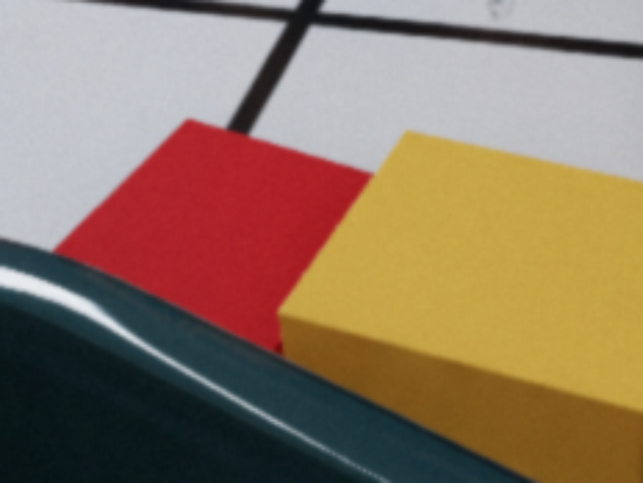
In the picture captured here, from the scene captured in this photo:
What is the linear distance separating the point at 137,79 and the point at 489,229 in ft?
0.320

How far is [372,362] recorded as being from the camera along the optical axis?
0.537 ft

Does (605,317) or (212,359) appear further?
(605,317)

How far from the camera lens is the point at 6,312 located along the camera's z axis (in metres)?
0.117

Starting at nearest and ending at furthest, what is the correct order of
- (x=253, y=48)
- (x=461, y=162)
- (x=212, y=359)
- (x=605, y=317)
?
1. (x=212, y=359)
2. (x=605, y=317)
3. (x=461, y=162)
4. (x=253, y=48)

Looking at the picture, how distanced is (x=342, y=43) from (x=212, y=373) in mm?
154

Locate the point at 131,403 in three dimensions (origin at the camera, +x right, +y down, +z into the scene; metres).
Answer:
(-0.013, 0.011, 0.113)

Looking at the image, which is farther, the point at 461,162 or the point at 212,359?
the point at 461,162

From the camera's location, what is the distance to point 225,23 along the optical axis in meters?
0.264

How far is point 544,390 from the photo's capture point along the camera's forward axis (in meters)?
0.155

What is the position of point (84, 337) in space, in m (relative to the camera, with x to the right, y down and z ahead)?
(-0.016, 0.006, 0.113)

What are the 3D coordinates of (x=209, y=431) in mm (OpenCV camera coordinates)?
(-7, 12, 109)

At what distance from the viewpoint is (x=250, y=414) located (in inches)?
4.17

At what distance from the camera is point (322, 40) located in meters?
0.258

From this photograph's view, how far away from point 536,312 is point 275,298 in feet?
0.101

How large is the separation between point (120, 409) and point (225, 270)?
0.069m

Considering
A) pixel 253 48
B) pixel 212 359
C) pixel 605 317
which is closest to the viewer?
pixel 212 359

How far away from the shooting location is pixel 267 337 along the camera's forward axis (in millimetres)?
174

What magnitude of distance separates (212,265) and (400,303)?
2.8 centimetres

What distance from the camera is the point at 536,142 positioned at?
0.234 metres

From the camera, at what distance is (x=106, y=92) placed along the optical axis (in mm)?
253
